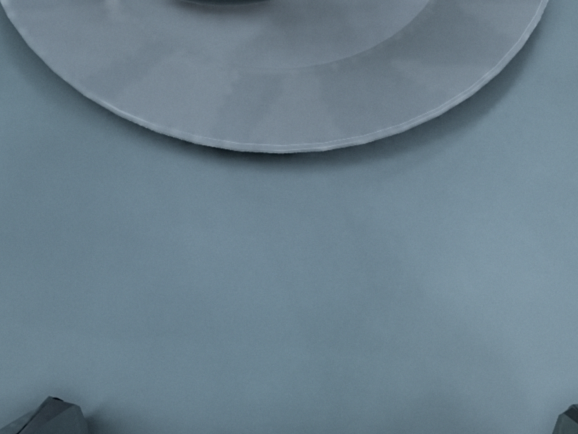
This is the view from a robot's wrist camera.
Query: How far is the fingertip position from pixel [56, 78]?
Result: 3.8 in
Query: With respect to the gripper, is pixel [470, 411] located on the left or on the right?
Result: right
Query: How far ahead of the fingertips, along the approach axis, is pixel [470, 411]?
Result: 0.4 in
